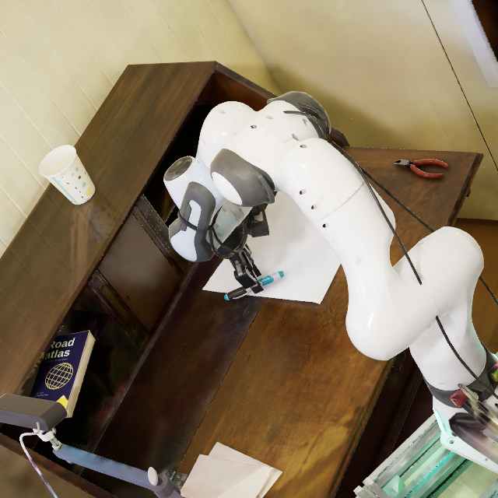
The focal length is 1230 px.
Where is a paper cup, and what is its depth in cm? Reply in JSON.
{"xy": [71, 175], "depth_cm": 258.2}
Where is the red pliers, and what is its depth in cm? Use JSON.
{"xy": [422, 173], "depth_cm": 261.7}
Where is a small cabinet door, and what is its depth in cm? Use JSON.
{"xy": [148, 269], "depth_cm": 264.5}
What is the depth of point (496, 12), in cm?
286.8
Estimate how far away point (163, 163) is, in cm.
281.7
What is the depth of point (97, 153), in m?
2.744
